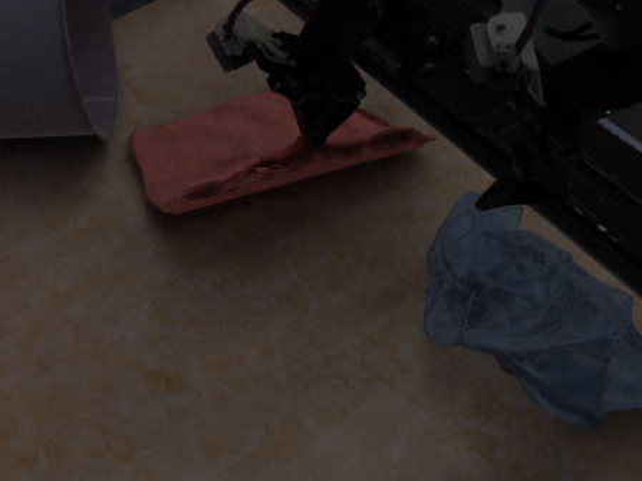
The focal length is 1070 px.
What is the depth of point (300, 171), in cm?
116.4
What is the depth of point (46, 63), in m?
1.171
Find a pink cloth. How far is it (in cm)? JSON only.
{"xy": [220, 167], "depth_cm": 123.7}
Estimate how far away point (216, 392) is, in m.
1.074
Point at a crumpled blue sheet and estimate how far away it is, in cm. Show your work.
Pixel: (559, 351)
Opposite edges: (504, 373), (575, 261)
Apparent span = √((575 − 504)² + (373 − 261)²) = 133 px
Physical span ≈ 12.8 cm
Distance = focal length × physical span / apparent span = 1070 × 12.8 / 133 = 103.0 cm
